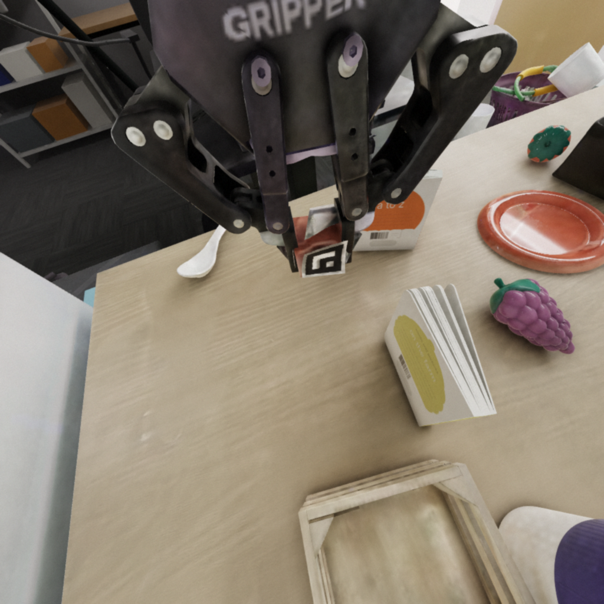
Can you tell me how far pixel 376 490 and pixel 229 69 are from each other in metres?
0.214

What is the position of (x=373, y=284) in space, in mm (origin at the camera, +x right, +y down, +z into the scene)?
(90, -23, 295)

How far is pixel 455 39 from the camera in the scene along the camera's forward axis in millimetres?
72

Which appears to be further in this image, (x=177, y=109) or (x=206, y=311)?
(x=206, y=311)

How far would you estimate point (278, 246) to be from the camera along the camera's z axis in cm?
14.7

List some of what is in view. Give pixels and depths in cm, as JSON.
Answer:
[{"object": "white cup", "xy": [581, 72], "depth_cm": 54.2}, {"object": "strawberry", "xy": [543, 148], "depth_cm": 34.8}, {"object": "red-orange plate", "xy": [558, 238], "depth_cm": 29.0}, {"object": "small red box", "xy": [330, 253], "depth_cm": 13.6}, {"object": "white book", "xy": [455, 391], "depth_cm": 14.0}, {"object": "white spoon", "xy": [202, 260], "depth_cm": 34.6}]

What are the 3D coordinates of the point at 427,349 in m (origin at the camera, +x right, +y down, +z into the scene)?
(0.086, 0.033, 0.162)

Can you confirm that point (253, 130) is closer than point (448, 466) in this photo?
Yes

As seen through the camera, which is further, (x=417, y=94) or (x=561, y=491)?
(x=561, y=491)

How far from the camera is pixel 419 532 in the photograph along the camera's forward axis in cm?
17.6

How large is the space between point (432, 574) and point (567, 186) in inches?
19.10

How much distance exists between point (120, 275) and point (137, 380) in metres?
0.183

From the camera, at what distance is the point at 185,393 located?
0.257 m

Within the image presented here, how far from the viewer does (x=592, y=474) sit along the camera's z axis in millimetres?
183

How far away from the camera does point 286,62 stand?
71 millimetres

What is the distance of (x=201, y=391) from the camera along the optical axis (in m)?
0.255

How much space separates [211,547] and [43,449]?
0.829 feet

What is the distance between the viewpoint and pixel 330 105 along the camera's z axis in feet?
0.260
